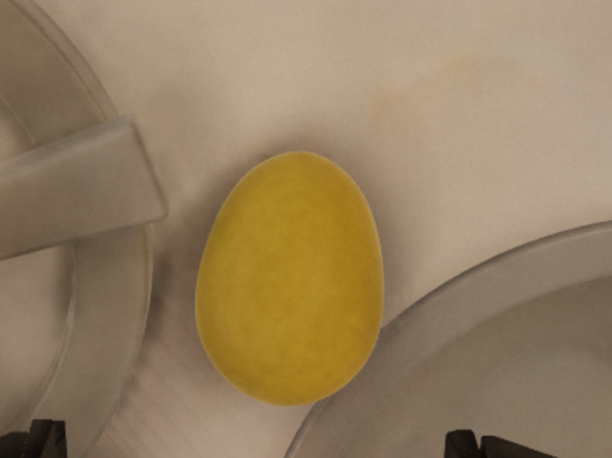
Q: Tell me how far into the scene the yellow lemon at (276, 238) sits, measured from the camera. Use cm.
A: 18.7 cm
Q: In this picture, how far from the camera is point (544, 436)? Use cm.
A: 30.4 cm
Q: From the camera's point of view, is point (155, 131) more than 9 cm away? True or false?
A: true
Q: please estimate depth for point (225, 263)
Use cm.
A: 19.1 cm
